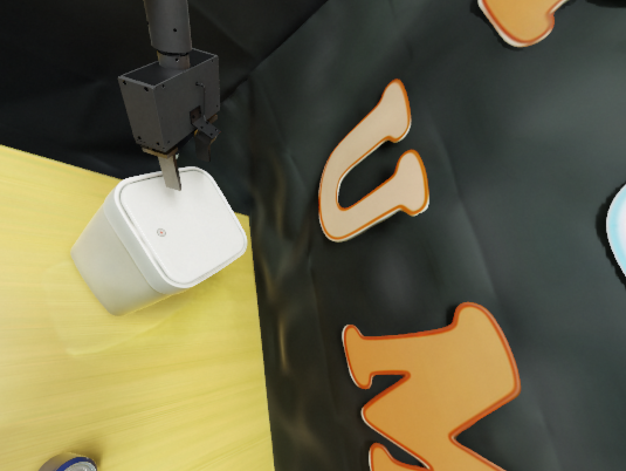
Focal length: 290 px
farthest of the spot at [35, 364] and the spot at [269, 214] = the spot at [269, 214]
farthest of the spot at [22, 116] and the white garbage bin @ [118, 254] = the spot at [22, 116]
farthest of the spot at [380, 401] and the spot at [243, 429] = the spot at [243, 429]
farthest of the spot at [612, 52] and the spot at [270, 169] = the spot at [270, 169]
